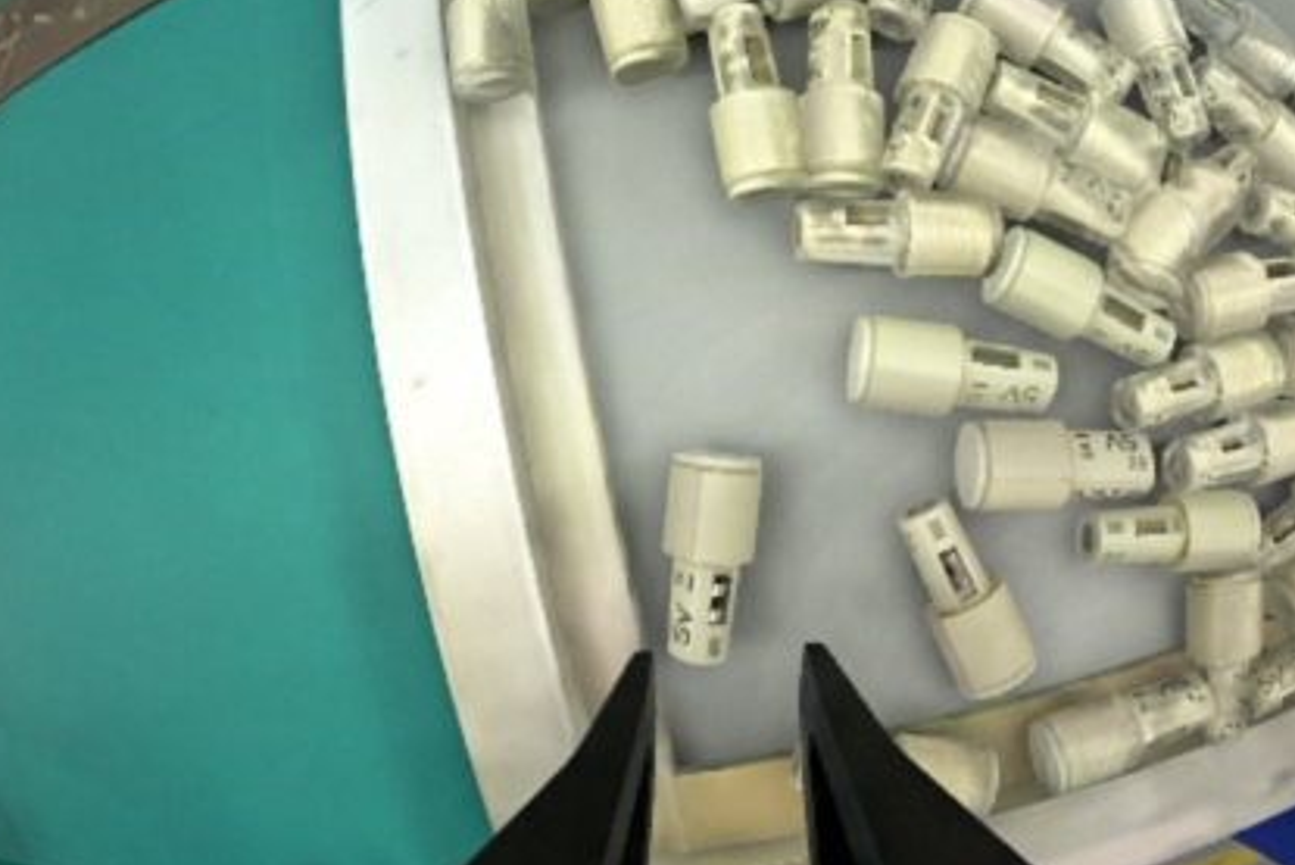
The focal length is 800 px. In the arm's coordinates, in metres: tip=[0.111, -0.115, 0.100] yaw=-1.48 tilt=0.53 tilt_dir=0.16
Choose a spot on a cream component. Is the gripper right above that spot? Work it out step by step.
Cream component: pixel (478, 17)
Going straight down, the gripper lands at: (730, 620)
Offset right in the picture ≈ -0.055 m
Offset up in the picture ≈ 0.132 m
Picture right, in the arm's axes = (cos(yaw), sin(yaw)) = (cos(-1.48), sin(-1.48)) = (0.091, -0.996)
Picture up, in the arm's axes = (-sin(yaw), cos(yaw)) = (0.996, 0.091)
Move = offset right × picture right + offset up × picture up = -0.055 × (0.091, -0.996) + 0.132 × (0.996, 0.091) = (0.126, 0.067) m
New position = tip + move = (0.111, -0.115) + (0.126, 0.067) = (0.237, -0.048) m
Length of the move = √(0.126² + 0.067²) = 0.143 m
Lined up (within 0.02 m)? 0.143 ≥ 0.02, so no
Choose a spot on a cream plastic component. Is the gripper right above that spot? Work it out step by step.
Cream plastic component: pixel (697, 494)
Going straight down, the gripper lands at: (730, 620)
Offset right in the picture ≈ -0.007 m
Offset up in the picture ≈ 0.028 m
Picture right, in the arm's axes = (cos(yaw), sin(yaw)) = (cos(-1.48), sin(-1.48)) = (0.091, -0.996)
Picture up, in the arm's axes = (-sin(yaw), cos(yaw)) = (0.996, 0.091)
Move = offset right × picture right + offset up × picture up = -0.007 × (0.091, -0.996) + 0.028 × (0.996, 0.091) = (0.027, 0.010) m
New position = tip + move = (0.111, -0.115) + (0.027, 0.010) = (0.138, -0.105) m
Length of the move = √(0.027² + 0.010²) = 0.029 m
Lined up (within 0.02 m)? 0.029 ≥ 0.02, so no
